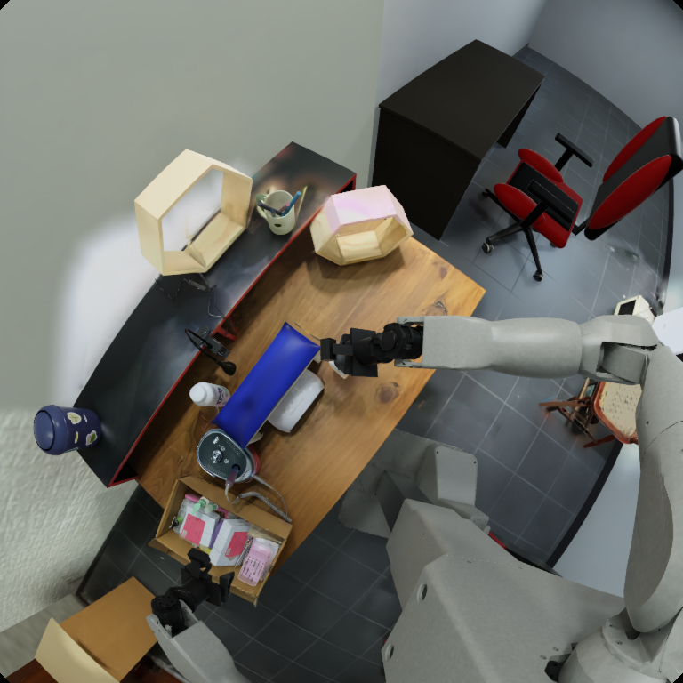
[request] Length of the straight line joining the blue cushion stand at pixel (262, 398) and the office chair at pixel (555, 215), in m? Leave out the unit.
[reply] 1.665
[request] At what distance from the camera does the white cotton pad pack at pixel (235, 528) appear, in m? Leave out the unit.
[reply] 0.745
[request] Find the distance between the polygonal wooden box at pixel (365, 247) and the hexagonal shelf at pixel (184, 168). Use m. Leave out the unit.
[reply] 0.576
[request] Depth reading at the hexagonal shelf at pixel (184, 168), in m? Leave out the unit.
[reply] 0.565
